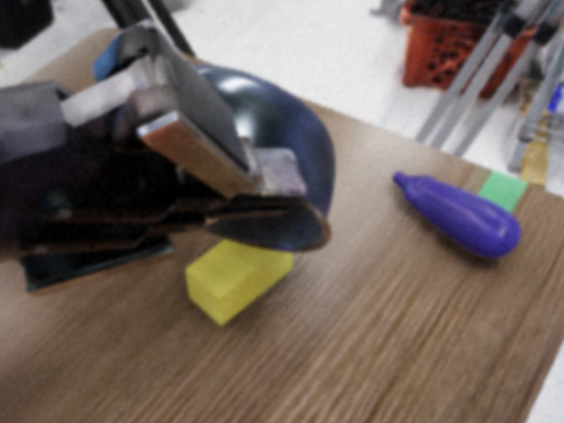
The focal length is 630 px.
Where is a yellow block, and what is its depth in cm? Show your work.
Pixel: (225, 281)
Edges: (217, 245), (258, 297)
Apparent size = √((258 − 217)² + (297 − 245)²) = 66 px
Real size ≈ 4.0 cm
Distance from the camera = focal length × real size / apparent size = 630 × 4.0 / 66 = 38.2 cm
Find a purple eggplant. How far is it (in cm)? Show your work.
Pixel: (441, 206)
Edges: (397, 184), (516, 244)
Apparent size = √((516 − 397)² + (244 − 184)²) = 133 px
Real size ≈ 8.5 cm
Distance from the camera = focal length × real size / apparent size = 630 × 8.5 / 133 = 40.3 cm
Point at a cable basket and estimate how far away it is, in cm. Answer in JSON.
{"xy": [450, 15], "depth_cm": 143.3}
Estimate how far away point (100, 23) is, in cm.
194.7
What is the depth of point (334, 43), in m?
1.775
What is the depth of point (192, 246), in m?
0.410
